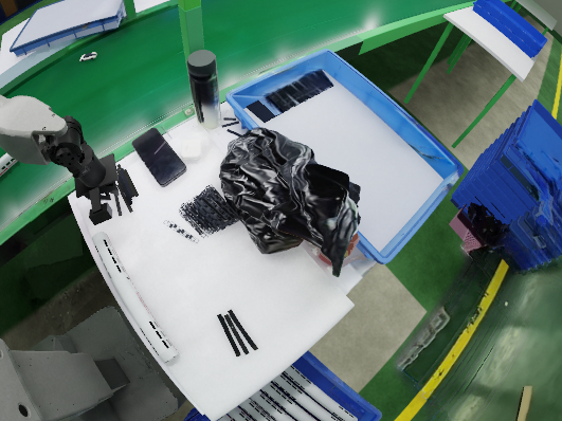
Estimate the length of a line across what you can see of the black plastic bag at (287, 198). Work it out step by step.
Physical span ≈ 23.4 cm
Edge pixels: (265, 254), (309, 147)
Span in pixels = √((309 − 265)² + (254 − 147)²) = 116 px
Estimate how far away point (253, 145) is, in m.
0.62
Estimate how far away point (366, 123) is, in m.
0.84
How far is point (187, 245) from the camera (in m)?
0.57
